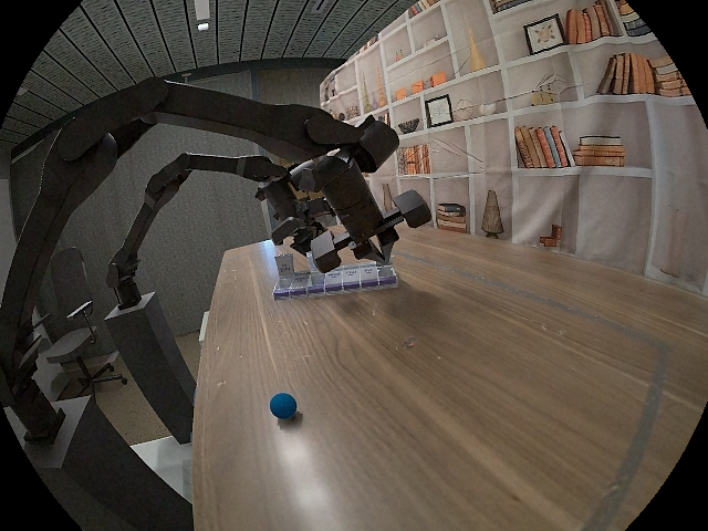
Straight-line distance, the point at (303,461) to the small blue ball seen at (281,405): 5.3cm.
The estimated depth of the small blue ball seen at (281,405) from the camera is 19.2cm.
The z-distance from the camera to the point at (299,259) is 72.9cm.
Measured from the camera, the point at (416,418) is 18.6cm away.
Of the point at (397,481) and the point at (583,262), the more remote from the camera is the point at (583,262).
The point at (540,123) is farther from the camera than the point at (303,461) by 28.8cm.
